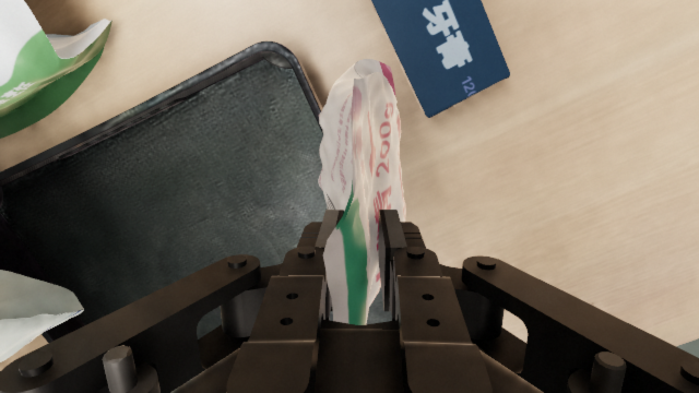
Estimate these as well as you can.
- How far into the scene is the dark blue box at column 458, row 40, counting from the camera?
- 24.8 cm.
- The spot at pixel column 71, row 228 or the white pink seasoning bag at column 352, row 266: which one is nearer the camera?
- The white pink seasoning bag at column 352, row 266.
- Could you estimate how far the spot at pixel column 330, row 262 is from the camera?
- 9.8 cm.
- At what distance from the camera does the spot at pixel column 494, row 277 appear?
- 10.5 cm.
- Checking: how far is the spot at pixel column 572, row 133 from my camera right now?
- 30.1 cm.
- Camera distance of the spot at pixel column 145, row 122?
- 30.3 cm.
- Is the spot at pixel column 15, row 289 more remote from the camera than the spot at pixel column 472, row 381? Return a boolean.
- True
